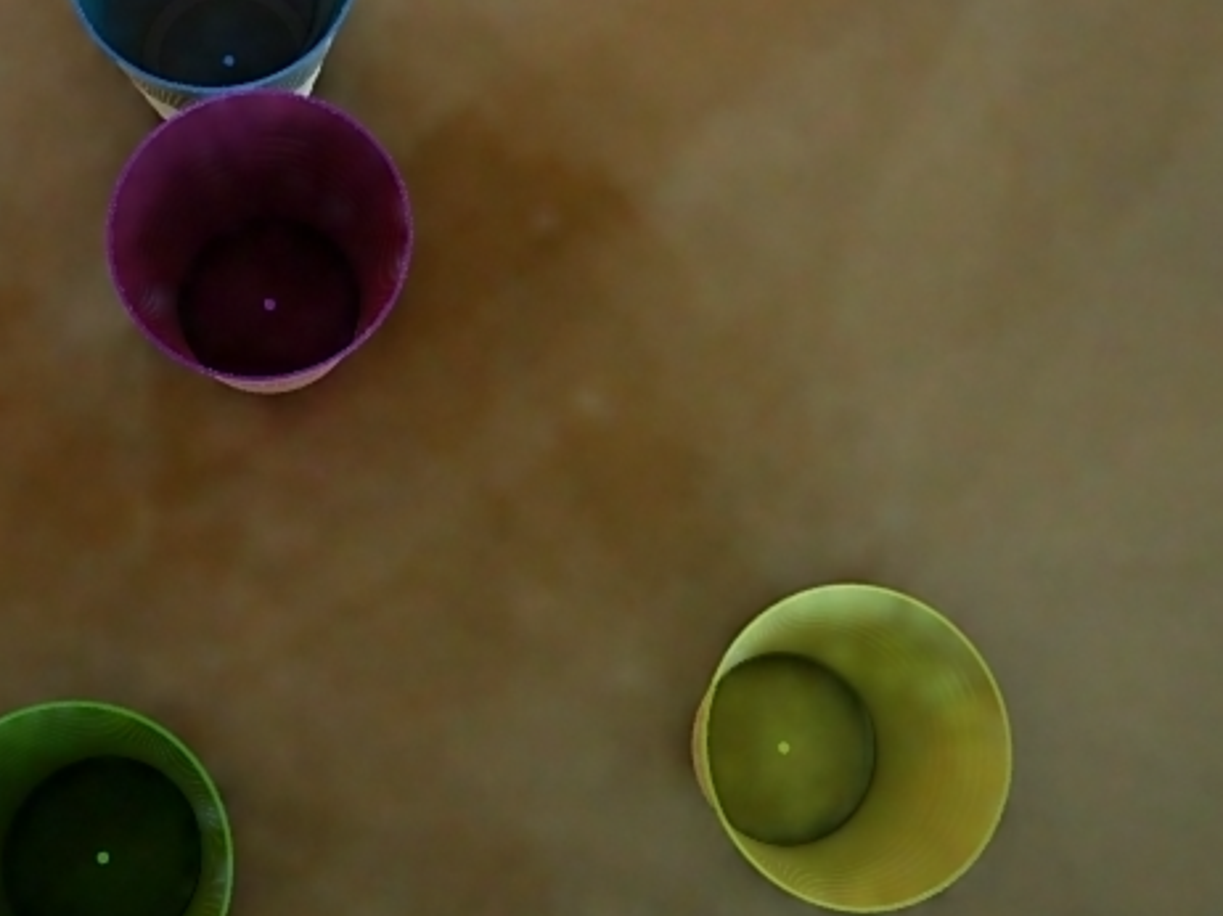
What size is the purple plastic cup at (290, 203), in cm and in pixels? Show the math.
Real size ≈ 7.9 cm
Endpoints: (153, 341), (365, 129)
Size in pixels = sqrt((365 - 153)^2 + (341 - 129)^2) = 300 px
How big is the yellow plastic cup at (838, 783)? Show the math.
Real size ≈ 7.8 cm
Endpoints: (786, 889), (927, 606)
Size in pixels = sqrt((927 - 786)^2 + (889 - 606)^2) = 316 px
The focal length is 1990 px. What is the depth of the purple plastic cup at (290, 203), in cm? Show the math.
Depth = focal length * real size / size in pixels = 1990 * 7.9 / 300 = 52.4 cm
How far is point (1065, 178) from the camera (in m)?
0.615
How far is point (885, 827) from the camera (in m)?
0.529
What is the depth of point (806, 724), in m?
0.559
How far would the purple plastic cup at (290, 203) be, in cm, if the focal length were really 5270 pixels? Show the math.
Depth = focal length * real size / size in pixels = 5270 * 7.9 / 300 = 138.8 cm
